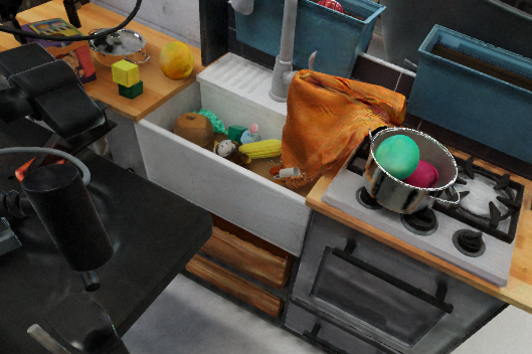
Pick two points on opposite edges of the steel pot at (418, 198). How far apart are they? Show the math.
True size ≈ 12.8 cm
Opposite edges: (365, 166), (457, 176)
Apparent size = sqrt((457 - 365)^2 + (176 - 166)^2) = 93 px
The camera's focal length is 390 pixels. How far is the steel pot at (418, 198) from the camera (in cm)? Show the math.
Depth = focal length * true size / apparent size = 390 * 12.8 / 93 = 53.7 cm
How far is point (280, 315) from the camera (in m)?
1.033
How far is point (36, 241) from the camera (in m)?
0.338
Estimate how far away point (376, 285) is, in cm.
70.7
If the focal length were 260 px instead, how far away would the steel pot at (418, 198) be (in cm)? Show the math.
Depth = focal length * true size / apparent size = 260 * 12.8 / 93 = 35.8 cm
